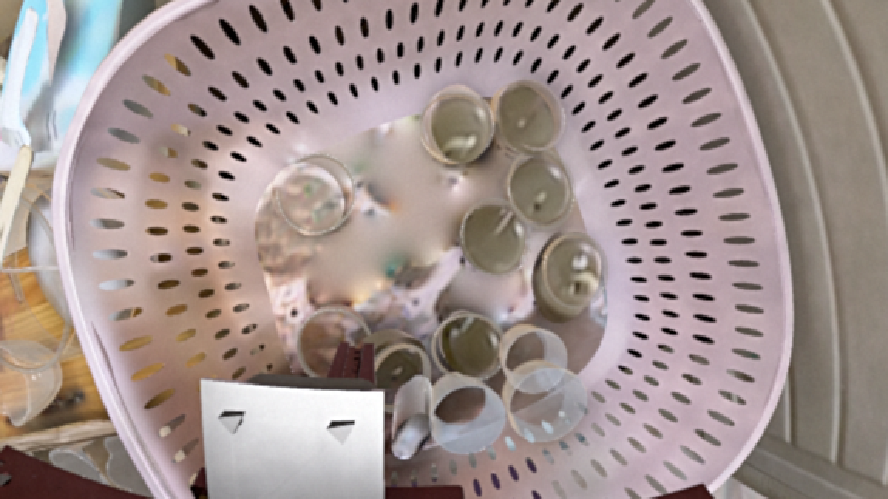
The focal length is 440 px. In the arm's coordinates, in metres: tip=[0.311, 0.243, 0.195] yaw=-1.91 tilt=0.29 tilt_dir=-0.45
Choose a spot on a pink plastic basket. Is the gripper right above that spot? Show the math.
Pink plastic basket: at (393, 252)
Where the gripper would land: (368, 319)
Offset right in the picture ≈ 0.015 m
Offset up in the picture ≈ 0.039 m
Picture right, in the arm's axes = (cos(yaw), sin(yaw)) = (cos(-1.91), sin(-1.91)) = (-0.333, -0.943)
Picture up, in the arm's axes = (-sin(yaw), cos(yaw)) = (0.943, -0.333)
Move = offset right × picture right + offset up × picture up = 0.015 × (-0.333, -0.943) + 0.039 × (0.943, -0.333) = (0.032, -0.027) m
Goal = tip + move = (0.311, 0.243) + (0.032, -0.027) = (0.343, 0.216) m
Length of the move = √(0.032² + (-0.027)²) = 0.042 m
Lined up (within 0.02 m)? 0.042 ≥ 0.02, so no
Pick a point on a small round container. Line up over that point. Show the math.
Small round container: at (487, 243)
Where the gripper would land: (368, 319)
Offset right in the picture ≈ 0.068 m
Offset up in the picture ≈ 0.044 m
Picture right, in the arm's axes = (cos(yaw), sin(yaw)) = (cos(-1.91), sin(-1.91)) = (-0.333, -0.943)
Picture up, in the arm's axes = (-sin(yaw), cos(yaw)) = (0.943, -0.333)
Move = offset right × picture right + offset up × picture up = 0.068 × (-0.333, -0.943) + 0.044 × (0.943, -0.333) = (0.019, -0.079) m
Goal = tip + move = (0.311, 0.243) + (0.019, -0.079) = (0.330, 0.164) m
Length of the move = √(0.019² + (-0.079)²) = 0.081 m
Lined up to begin with (within 0.02 m)? 0.081 ≥ 0.02, so no
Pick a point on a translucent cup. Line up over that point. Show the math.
Translucent cup: at (488, 422)
Where the gripper would land: (368, 319)
Offset right in the picture ≈ 0.072 m
Offset up in the picture ≈ -0.065 m
Picture right, in the arm's axes = (cos(yaw), sin(yaw)) = (cos(-1.91), sin(-1.91)) = (-0.333, -0.943)
Picture up, in the arm's axes = (-sin(yaw), cos(yaw)) = (0.943, -0.333)
Move = offset right × picture right + offset up × picture up = 0.072 × (-0.333, -0.943) + (-0.065) × (0.943, -0.333) = (-0.085, -0.046) m
Goal = tip + move = (0.311, 0.243) + (-0.085, -0.046) = (0.226, 0.197) m
Length of the move = √((-0.085)² + (-0.046)²) = 0.097 m
Lined up to begin with (within 0.02 m)? 0.097 ≥ 0.02, so no
